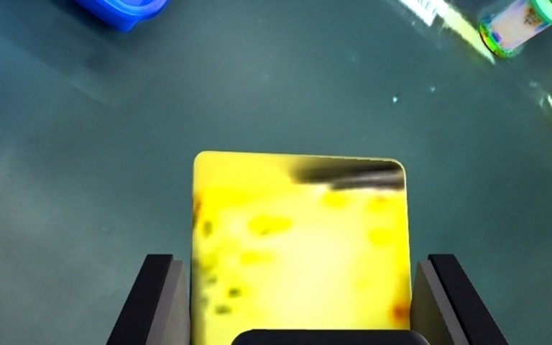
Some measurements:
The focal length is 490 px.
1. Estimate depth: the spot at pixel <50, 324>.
The depth of the spot at pixel <50, 324> is 32.8 cm.
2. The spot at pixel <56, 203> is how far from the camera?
Seen from the camera, the spot at pixel <56, 203> lies at a depth of 35.2 cm.
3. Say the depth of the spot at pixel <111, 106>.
The z-distance from the camera to the spot at pixel <111, 106> is 39.0 cm.
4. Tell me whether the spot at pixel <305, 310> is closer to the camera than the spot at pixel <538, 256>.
Yes
